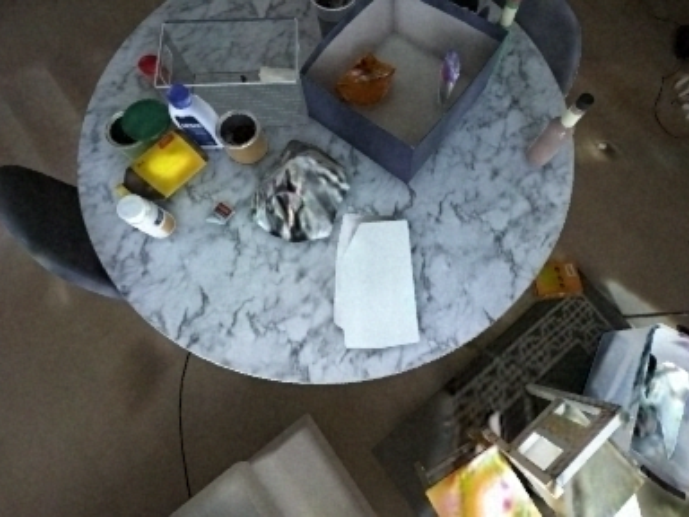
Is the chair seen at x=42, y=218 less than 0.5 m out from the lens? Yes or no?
no
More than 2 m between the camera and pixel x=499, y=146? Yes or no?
no
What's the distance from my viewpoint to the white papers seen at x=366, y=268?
0.634 m
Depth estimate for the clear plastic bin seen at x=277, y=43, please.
0.705 m
